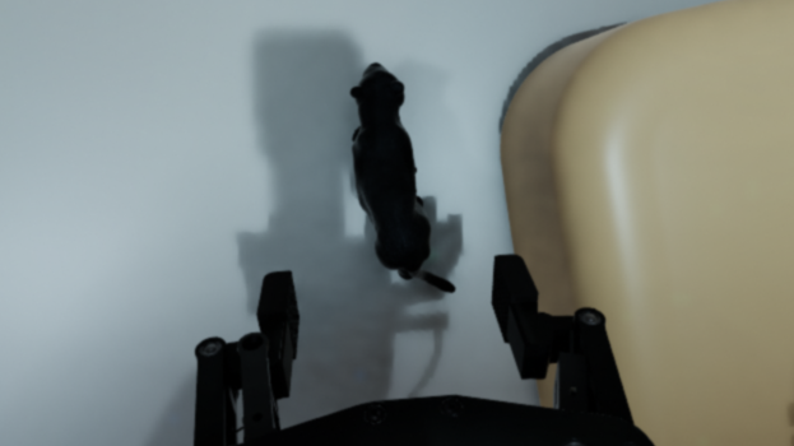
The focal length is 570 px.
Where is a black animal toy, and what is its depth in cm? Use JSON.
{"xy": [404, 241], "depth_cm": 22.6}
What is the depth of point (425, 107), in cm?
27.3
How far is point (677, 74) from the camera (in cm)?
19.5
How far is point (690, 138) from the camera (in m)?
0.197
